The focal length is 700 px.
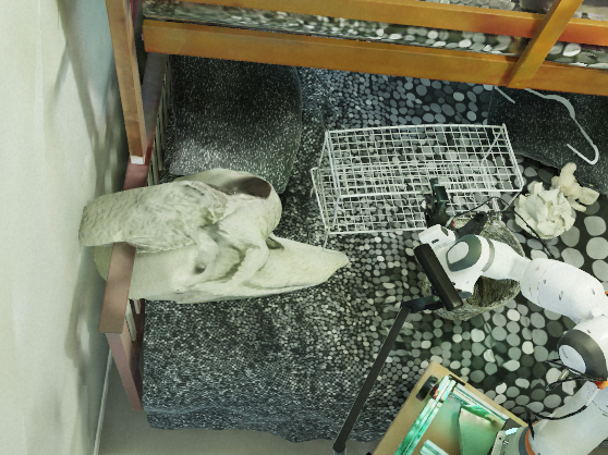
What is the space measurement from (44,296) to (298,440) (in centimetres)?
119.8

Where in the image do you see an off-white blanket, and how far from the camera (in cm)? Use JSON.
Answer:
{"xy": [210, 211], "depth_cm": 202.4}

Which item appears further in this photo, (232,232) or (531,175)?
(531,175)

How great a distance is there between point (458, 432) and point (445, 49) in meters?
1.074

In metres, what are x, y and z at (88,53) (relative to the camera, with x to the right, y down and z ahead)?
(-0.622, -0.502, 2.009)

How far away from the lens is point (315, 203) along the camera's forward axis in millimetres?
2352

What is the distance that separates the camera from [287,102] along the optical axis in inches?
92.56

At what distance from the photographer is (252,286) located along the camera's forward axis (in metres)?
2.098

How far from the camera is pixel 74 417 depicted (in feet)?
7.124

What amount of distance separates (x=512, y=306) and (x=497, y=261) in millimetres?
545

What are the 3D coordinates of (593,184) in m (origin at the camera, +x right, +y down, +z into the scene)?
(0.999, -0.148, 2.428)

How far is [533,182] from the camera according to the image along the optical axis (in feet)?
8.108

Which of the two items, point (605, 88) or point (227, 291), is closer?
point (605, 88)

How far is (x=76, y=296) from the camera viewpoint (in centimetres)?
207.9

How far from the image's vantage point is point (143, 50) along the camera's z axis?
3068 mm

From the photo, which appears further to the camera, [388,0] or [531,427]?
[531,427]

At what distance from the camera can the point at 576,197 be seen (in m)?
2.426

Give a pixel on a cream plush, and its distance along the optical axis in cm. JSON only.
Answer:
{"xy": [582, 193], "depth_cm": 241.5}

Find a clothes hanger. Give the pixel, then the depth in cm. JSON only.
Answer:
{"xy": [561, 98], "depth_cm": 249.6}

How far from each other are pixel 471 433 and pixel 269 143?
3.554ft
